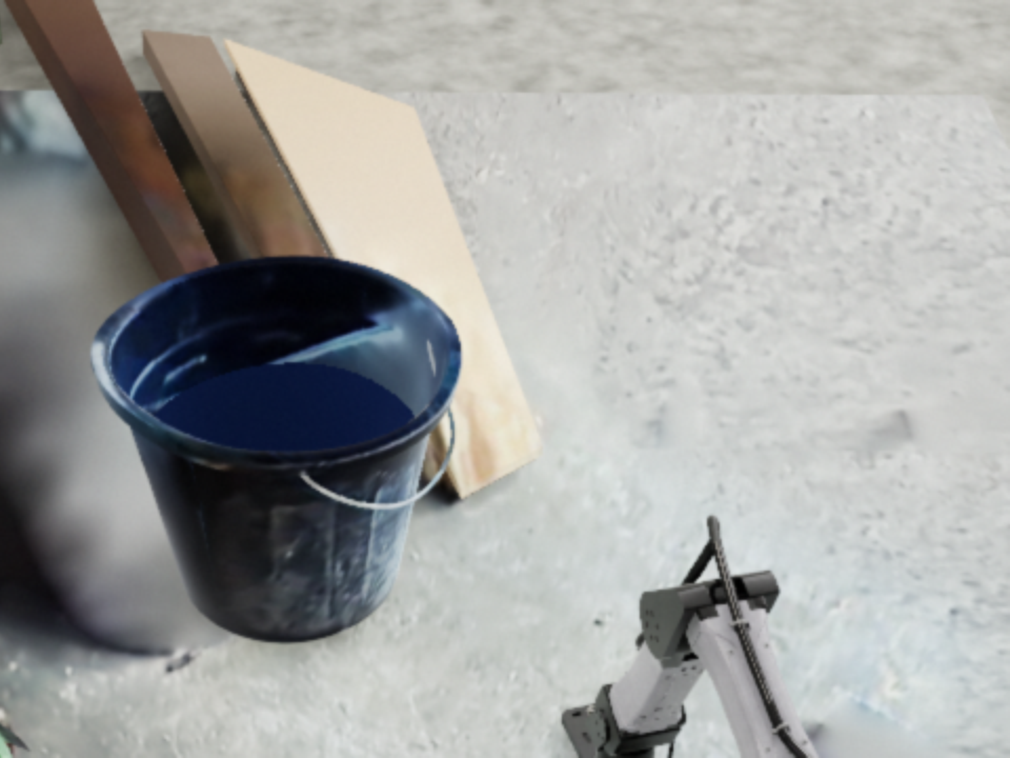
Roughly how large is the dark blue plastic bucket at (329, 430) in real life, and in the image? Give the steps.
Actual size: about 44.2 cm
Edges: (236, 261), (382, 604)
Size in the image = sqrt((382 - 236)^2 + (604 - 261)^2) = 373 px
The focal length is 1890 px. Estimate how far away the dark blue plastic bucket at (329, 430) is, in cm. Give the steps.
Distance from the camera = focal length * actual size / size in the image = 1890 * 44.2 / 373 = 224.0 cm
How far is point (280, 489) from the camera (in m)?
2.034
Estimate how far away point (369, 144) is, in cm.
306.4
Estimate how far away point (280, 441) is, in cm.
239.3
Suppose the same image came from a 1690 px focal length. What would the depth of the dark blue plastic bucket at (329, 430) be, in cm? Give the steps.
Distance from the camera = focal length * actual size / size in the image = 1690 * 44.2 / 373 = 200.3 cm
